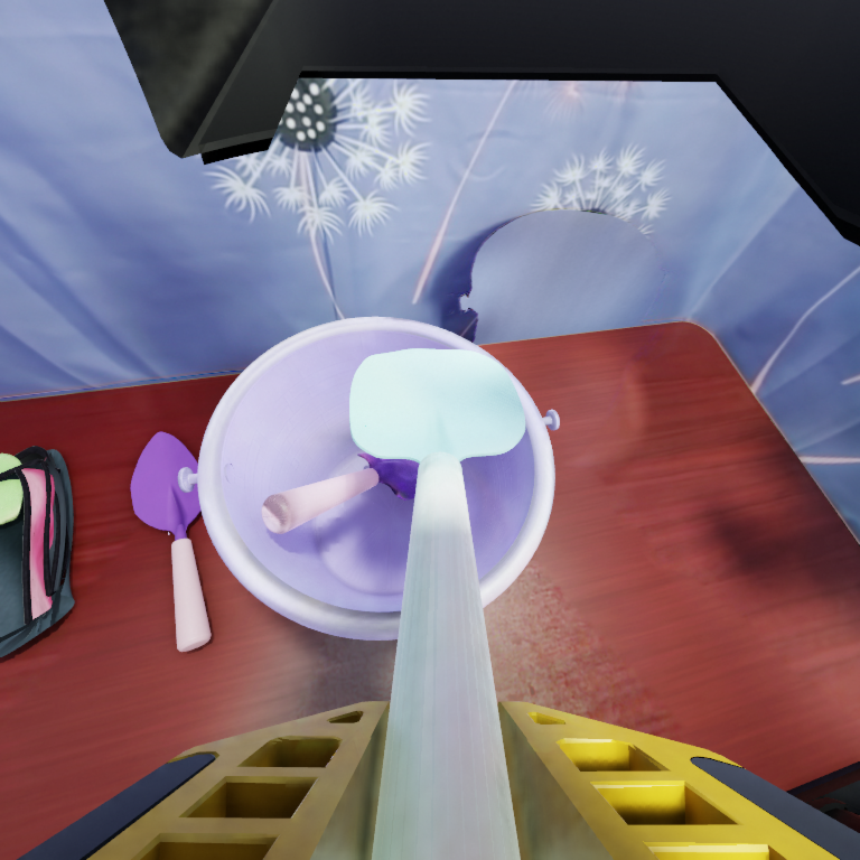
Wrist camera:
The alignment correction needed for the purple pink scoop seen at (302, 498) in the end effector's frame is 8.2 centimeters to the left and 2.3 centimeters up.
Taken left-right from the claw, the purple pink pointed trowel seen at (194, 632) is located 19.4 centimeters to the left.
Looking down the gripper's axis, the fingertips are behind the purple pink scoop seen at (302, 498) by 14.8 centimeters.
Measured from the camera, the purple pink pointed trowel seen at (194, 632) is 28.8 centimeters away.
